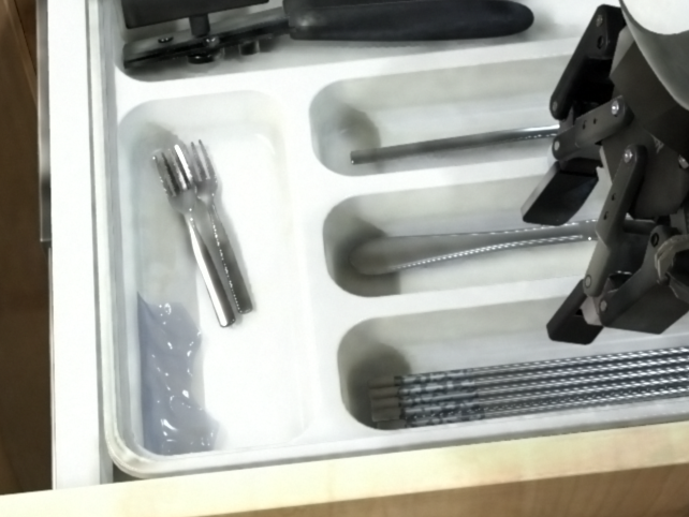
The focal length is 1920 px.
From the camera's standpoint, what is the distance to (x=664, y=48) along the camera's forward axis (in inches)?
21.64

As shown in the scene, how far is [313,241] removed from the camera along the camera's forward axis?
2.863ft

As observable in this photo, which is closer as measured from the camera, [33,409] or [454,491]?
[454,491]

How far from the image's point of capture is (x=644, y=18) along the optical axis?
553mm

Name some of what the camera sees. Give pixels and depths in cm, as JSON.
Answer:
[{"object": "black handled utensil", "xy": [396, 12], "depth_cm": 95.6}, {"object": "table knife", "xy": [378, 262], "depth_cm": 89.8}, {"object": "small metal utensil", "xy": [243, 297], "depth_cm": 89.3}, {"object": "translucent bag", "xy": [164, 402], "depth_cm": 86.3}]

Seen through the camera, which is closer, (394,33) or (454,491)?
(454,491)

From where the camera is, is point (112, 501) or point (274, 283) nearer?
point (112, 501)

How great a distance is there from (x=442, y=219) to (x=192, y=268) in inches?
4.73

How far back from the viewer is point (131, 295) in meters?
0.877

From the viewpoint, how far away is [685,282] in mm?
737

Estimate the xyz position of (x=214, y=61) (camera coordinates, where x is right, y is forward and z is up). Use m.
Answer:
(-0.066, 0.970, 0.099)

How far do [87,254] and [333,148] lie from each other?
0.141m

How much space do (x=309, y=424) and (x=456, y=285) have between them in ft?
0.324

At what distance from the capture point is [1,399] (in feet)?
4.605

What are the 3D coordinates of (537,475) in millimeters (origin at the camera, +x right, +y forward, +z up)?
(77, 770, -87)

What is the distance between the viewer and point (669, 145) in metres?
0.729

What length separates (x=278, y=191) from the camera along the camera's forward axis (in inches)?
36.46

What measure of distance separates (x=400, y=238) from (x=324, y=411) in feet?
0.369
